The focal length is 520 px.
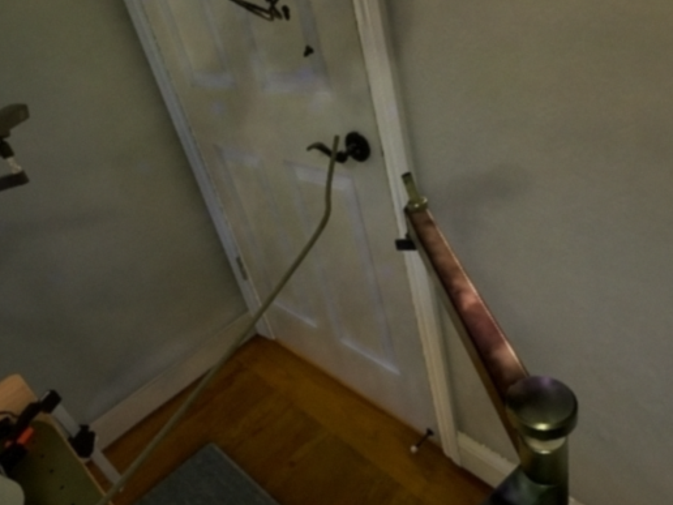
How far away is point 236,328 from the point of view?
201.1 cm

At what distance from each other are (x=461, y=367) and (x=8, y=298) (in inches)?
48.35

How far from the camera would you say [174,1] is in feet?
4.133

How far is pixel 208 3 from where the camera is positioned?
3.849 ft

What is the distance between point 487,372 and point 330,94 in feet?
2.751

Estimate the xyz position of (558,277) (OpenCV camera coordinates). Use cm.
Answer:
(35.9, 3.9, 85.8)

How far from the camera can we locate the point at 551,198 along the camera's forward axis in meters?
0.789

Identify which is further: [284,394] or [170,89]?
[284,394]

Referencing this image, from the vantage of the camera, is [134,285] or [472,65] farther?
[134,285]

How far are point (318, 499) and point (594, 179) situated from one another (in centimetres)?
112.4

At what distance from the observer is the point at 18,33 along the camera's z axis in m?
1.282

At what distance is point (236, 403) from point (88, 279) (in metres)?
0.642

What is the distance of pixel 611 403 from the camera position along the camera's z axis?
3.036 feet

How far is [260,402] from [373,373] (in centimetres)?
45.8

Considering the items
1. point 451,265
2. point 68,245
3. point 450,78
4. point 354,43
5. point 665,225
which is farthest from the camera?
point 68,245

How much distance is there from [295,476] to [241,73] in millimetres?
1110

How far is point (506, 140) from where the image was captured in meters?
0.788

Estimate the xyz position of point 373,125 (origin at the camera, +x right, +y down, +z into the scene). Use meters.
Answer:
(0.069, -0.240, 0.980)

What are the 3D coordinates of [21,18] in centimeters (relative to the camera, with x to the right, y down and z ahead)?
(-80.1, -59.3, 127.7)

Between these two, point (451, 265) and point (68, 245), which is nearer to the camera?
point (451, 265)

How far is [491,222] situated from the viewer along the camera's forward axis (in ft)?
2.951

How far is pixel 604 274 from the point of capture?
793mm

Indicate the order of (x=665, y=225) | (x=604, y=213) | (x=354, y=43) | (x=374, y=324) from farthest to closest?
(x=374, y=324) > (x=354, y=43) > (x=604, y=213) > (x=665, y=225)
